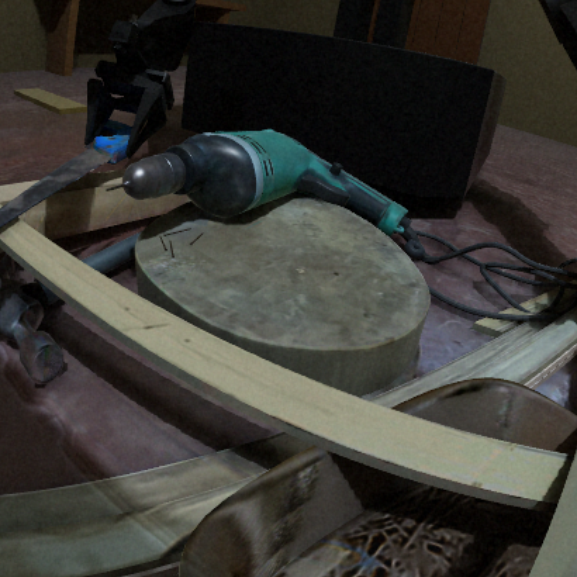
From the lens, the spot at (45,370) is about 275 mm away.
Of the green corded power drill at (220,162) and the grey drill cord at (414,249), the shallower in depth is the green corded power drill.
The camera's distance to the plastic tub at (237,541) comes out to 157 mm.
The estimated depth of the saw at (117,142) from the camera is 456 mm.
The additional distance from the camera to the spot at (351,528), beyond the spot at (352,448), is 32 mm.
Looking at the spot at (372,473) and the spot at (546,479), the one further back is the spot at (372,473).
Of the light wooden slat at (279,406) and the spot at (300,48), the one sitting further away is the spot at (300,48).
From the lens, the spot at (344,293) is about 338 mm away.
